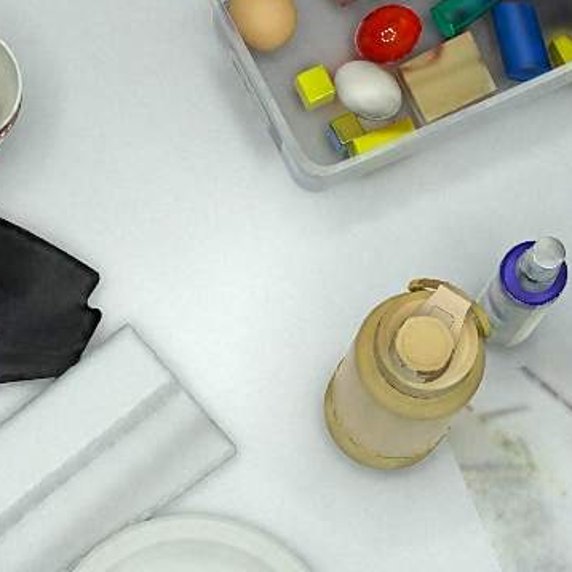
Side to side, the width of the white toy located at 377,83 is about 6 cm.
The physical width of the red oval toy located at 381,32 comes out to 5 cm.
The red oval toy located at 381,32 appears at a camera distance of 206 cm.
